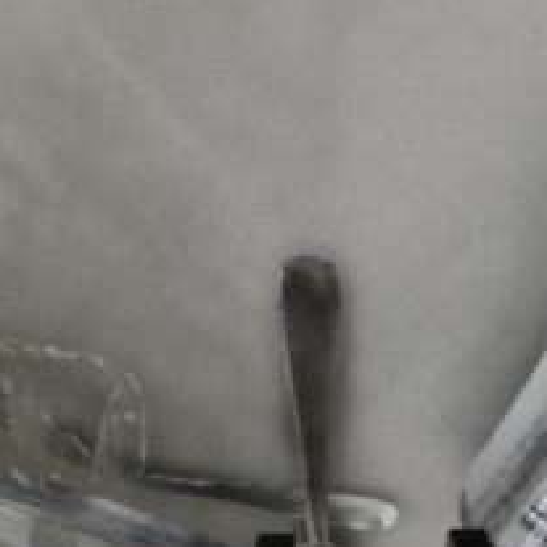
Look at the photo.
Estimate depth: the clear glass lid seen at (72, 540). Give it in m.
0.131m
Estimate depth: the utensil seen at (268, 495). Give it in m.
0.188m
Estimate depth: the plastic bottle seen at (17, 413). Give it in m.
0.134m
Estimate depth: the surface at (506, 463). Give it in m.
0.131m
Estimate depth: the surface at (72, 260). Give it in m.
0.159m
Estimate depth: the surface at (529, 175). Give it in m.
0.129m
